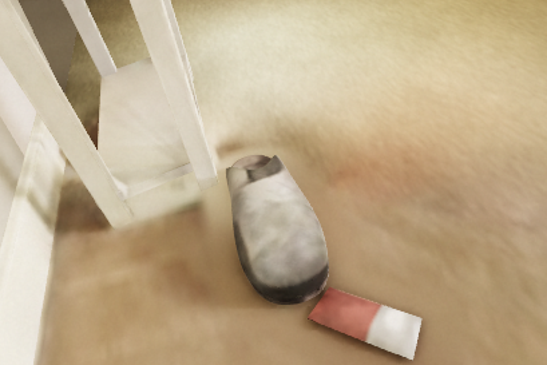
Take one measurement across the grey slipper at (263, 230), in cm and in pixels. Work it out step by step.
True span ≈ 10.5 cm
Opposite edges: (234, 237), (318, 220)
Apparent span = √((318 - 234)² + (237 - 220)²) = 86 px
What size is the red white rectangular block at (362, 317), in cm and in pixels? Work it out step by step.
True span ≈ 11.0 cm
Opposite edges: (319, 300), (417, 339)
Apparent span = √((417 - 319)² + (339 - 300)²) = 105 px
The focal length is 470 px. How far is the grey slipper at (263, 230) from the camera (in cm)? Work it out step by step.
Depth = focal length · true span / apparent span = 470 · 10.5 / 86 = 57.4 cm
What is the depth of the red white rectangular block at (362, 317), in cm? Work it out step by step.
Depth = focal length · true span / apparent span = 470 · 11.0 / 105 = 49.2 cm
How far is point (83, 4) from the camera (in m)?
0.835
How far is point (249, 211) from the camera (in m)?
0.585
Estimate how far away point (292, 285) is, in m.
0.536
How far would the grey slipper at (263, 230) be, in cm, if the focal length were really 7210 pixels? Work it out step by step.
Depth = focal length · true span / apparent span = 7210 · 10.5 / 86 = 880.3 cm
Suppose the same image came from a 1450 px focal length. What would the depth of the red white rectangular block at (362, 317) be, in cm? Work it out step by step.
Depth = focal length · true span / apparent span = 1450 · 11.0 / 105 = 151.9 cm
